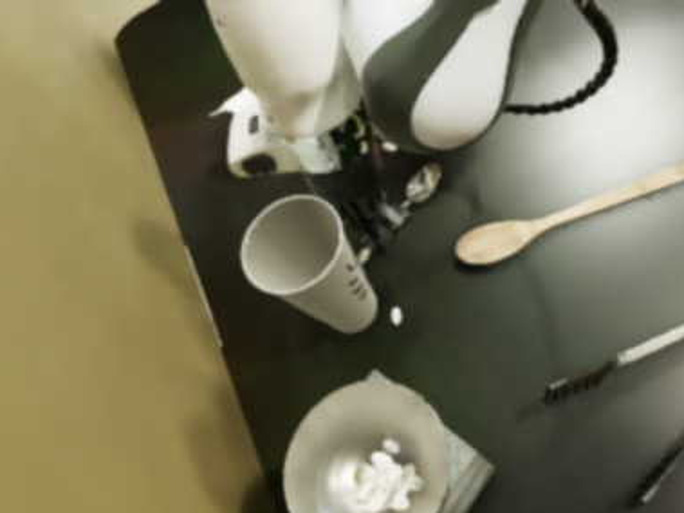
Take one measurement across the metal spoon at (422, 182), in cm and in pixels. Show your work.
Physical size ≈ 5.6 cm
Edges: (407, 198), (440, 166)
Size in pixels = √((440 − 407)² + (198 − 166)²) = 46 px
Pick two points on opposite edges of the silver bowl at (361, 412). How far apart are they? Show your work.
Physical size ≈ 12.0 cm
Edges: (288, 450), (450, 450)
Size in pixels = 450 − 288 = 162 px
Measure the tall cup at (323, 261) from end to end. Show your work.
Physical size ≈ 13.5 cm
Edges: (252, 224), (369, 285)
Size in pixels = √((369 − 252)² + (285 − 224)²) = 132 px
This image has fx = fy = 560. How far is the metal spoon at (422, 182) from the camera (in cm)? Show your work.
Distance = focal length × physical size / size in pixels = 560 × 5.6 / 46 = 68.2 cm
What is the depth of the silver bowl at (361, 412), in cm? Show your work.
Distance = focal length × physical size / size in pixels = 560 × 12.0 / 162 = 41.5 cm
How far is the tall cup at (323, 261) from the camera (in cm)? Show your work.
Distance = focal length × physical size / size in pixels = 560 × 13.5 / 132 = 57.3 cm
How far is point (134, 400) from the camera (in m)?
0.45
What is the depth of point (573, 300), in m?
0.58
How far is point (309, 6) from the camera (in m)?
0.36
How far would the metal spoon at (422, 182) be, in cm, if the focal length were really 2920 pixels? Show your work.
Distance = focal length × physical size / size in pixels = 2920 × 5.6 / 46 = 355.5 cm
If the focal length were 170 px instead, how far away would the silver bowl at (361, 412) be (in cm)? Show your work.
Distance = focal length × physical size / size in pixels = 170 × 12.0 / 162 = 12.6 cm
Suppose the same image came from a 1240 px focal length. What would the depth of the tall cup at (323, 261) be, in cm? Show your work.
Distance = focal length × physical size / size in pixels = 1240 × 13.5 / 132 = 126.8 cm
